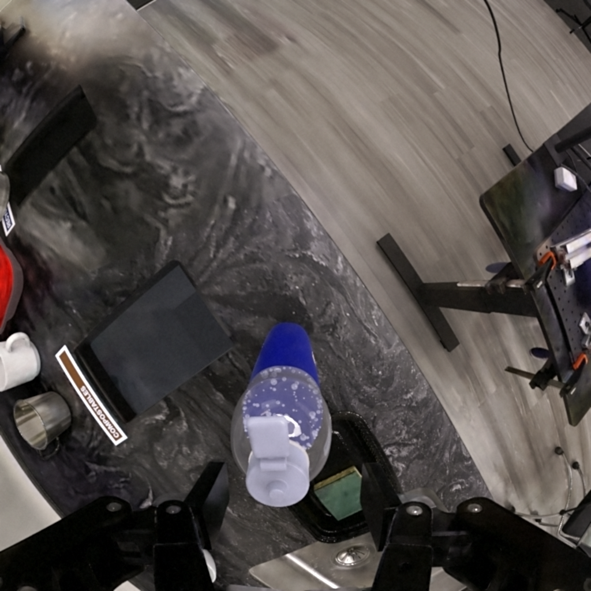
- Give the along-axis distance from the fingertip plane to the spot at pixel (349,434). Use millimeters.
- 280 mm
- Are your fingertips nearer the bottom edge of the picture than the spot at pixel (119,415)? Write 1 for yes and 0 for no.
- 1
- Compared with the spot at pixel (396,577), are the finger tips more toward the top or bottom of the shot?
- Top
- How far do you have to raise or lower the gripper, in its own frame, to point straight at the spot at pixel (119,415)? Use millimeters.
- 79 mm down
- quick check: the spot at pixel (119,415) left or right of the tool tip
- Left
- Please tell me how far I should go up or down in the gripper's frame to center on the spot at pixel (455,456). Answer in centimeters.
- 15.3 cm down
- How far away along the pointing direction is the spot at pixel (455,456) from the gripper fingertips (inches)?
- 11.5 in
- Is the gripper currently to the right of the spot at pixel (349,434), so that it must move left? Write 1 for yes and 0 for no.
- 0
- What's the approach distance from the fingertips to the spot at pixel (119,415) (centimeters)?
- 27.8 cm
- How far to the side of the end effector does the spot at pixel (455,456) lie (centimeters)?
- 26.3 cm to the right
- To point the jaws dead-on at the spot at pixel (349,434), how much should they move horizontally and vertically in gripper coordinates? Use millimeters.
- 77 mm to the right, then 88 mm down
